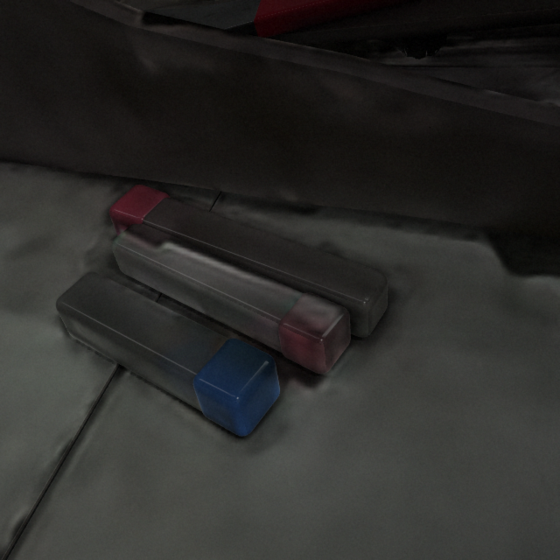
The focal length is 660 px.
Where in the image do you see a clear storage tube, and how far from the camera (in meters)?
[135, 320], 0.169 meters

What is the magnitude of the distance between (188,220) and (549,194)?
100 mm

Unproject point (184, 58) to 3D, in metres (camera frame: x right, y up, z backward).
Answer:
(-0.024, 0.055, -0.163)

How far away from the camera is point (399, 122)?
0.16 meters

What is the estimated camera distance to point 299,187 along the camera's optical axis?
0.660 ft

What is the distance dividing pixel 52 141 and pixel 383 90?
0.429 feet

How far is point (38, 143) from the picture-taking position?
235 millimetres

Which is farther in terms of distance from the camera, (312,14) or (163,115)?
(312,14)

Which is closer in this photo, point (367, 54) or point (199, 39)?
point (199, 39)

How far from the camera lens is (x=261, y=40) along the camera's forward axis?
6.10 inches

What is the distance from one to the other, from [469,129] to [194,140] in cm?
8.3

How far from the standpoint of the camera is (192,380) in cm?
15.6

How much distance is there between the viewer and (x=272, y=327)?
0.17m

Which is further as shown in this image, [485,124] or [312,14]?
[312,14]

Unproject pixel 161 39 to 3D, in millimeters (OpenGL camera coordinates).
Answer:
(-29, 58, -160)

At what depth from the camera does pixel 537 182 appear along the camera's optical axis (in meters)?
0.17

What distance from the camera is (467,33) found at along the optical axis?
0.27 m

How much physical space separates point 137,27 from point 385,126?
0.07 m
